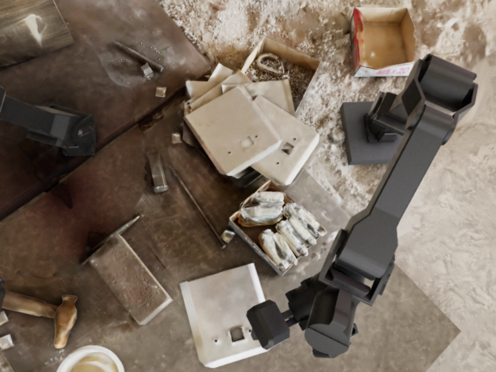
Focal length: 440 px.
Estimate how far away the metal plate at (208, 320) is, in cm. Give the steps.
True size ≈ 16.4 cm
Edge pixels: (216, 272), (240, 359)
Apparent size = √((240 − 216)² + (359 − 272)²) = 90 px
Depth = focal length × true size / apparent size = 440 × 16.4 / 90 = 80.2 cm
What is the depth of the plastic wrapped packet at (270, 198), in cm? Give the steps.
True size ≈ 5.9 cm
Edge pixels: (253, 197), (283, 199)
Apparent size = √((283 − 253)² + (199 − 197)²) = 30 px
Depth = focal length × true size / apparent size = 440 × 5.9 / 30 = 86.5 cm
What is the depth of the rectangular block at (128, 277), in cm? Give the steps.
True size ≈ 15.6 cm
Edge pixels: (102, 245), (156, 313)
Apparent size = √((156 − 102)² + (313 − 245)²) = 87 px
Depth = focal length × true size / apparent size = 440 × 15.6 / 87 = 78.9 cm
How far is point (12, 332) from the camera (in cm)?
79.7
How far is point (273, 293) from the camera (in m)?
0.846
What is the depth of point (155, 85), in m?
0.967
